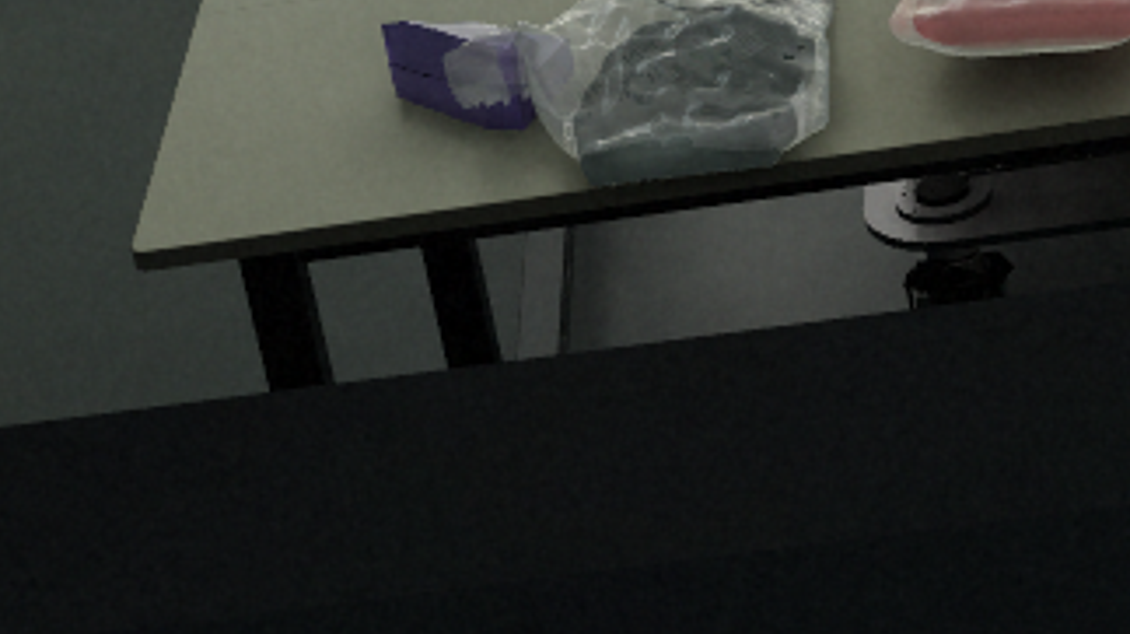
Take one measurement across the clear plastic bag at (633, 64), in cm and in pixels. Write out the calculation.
Actual span ~ 28.1 cm
Endpoints: (445, 64), (829, 64)
Apparent span = 829 - 445 = 384 px
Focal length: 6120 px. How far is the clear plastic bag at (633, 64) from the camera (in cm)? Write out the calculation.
Distance from the camera = focal length * actual span / apparent span = 6120 * 28.1 / 384 = 447.8 cm
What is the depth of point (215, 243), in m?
4.451
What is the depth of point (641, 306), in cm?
590.1
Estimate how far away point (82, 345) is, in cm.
602.5
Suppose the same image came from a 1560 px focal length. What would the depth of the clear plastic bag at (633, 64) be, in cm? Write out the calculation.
Distance from the camera = focal length * actual span / apparent span = 1560 * 28.1 / 384 = 114.2 cm
